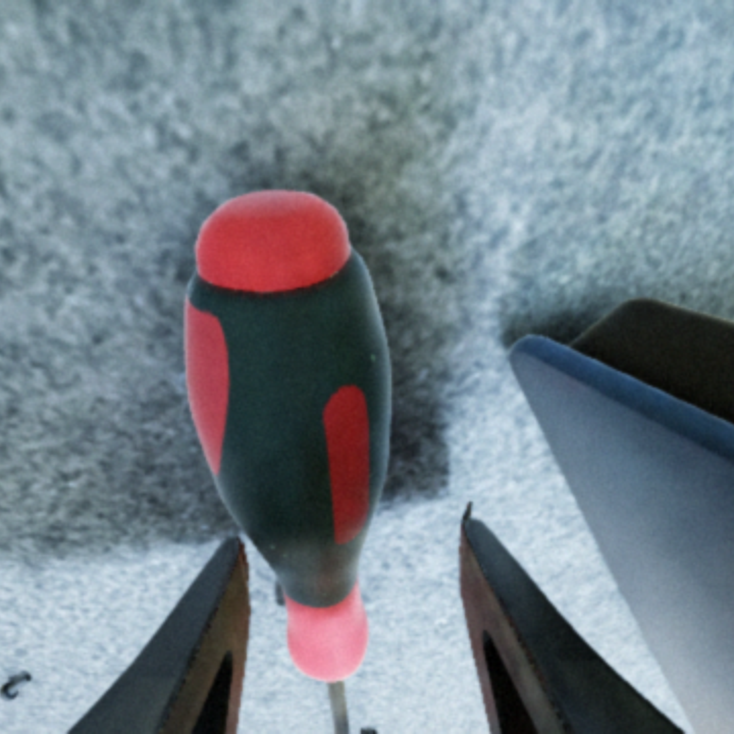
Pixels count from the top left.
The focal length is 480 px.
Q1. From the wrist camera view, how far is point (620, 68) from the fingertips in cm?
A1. 9.4

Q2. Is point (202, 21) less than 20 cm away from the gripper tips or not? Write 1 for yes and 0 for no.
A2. 1

